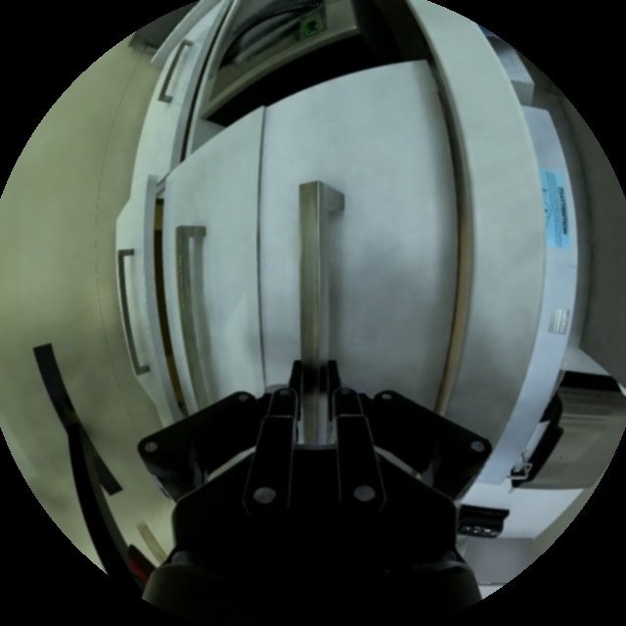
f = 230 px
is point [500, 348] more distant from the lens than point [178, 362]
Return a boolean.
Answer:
false
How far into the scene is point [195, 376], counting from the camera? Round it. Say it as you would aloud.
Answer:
twenty-three centimetres
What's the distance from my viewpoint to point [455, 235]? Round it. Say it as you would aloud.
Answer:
ten centimetres
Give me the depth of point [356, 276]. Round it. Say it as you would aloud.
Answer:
fourteen centimetres
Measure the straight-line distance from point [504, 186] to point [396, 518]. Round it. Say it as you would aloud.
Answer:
thirteen centimetres
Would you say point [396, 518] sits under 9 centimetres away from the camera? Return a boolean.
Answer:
true
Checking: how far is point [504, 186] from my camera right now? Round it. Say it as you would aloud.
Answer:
six centimetres
